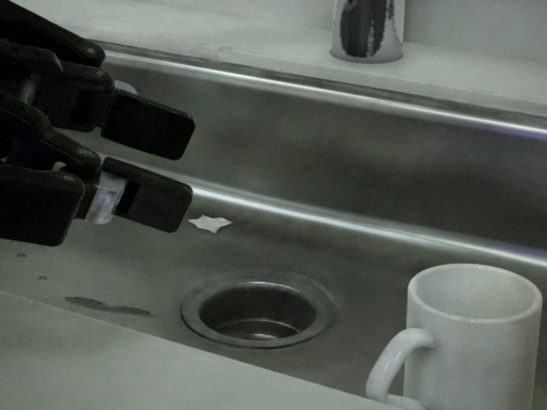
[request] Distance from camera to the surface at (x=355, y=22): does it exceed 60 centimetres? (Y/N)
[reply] Y.
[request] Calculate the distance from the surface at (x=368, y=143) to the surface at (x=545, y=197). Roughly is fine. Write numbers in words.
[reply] Fourteen centimetres.
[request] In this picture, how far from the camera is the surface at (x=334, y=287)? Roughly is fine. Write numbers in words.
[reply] Eighty-nine centimetres.
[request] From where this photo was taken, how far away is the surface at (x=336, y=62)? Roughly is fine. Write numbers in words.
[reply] Ninety-three centimetres.
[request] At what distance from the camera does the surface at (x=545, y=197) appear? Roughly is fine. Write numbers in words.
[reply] Eighty-six centimetres.
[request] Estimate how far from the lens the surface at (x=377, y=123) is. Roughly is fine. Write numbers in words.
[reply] Ninety centimetres.
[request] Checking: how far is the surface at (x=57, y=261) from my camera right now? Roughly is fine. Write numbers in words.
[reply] Ninety centimetres.
